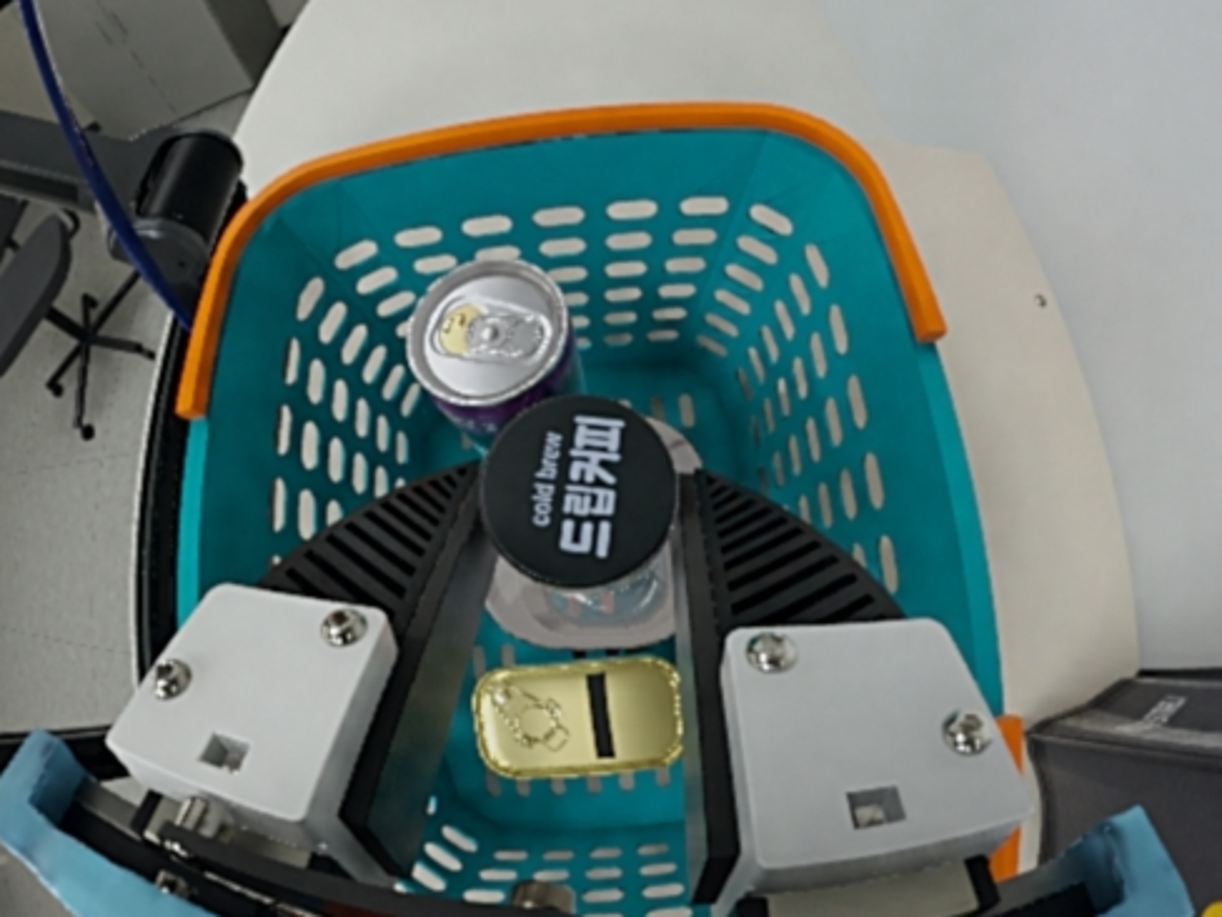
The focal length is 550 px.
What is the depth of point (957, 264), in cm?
36.9
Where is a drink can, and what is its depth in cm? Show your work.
Pixel: (456, 339)
Edge pixels: (425, 389), (565, 302)
Span in the image = sqrt((565 - 425)**2 + (389 - 302)**2) = 165 px
Physical span ~ 5.3 cm
Distance = focal length * physical span / span in the image = 550 * 5.3 / 165 = 17.7 cm
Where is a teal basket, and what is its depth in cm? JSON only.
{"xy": [862, 226], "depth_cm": 18.6}
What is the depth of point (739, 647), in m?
0.068
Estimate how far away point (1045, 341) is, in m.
0.351
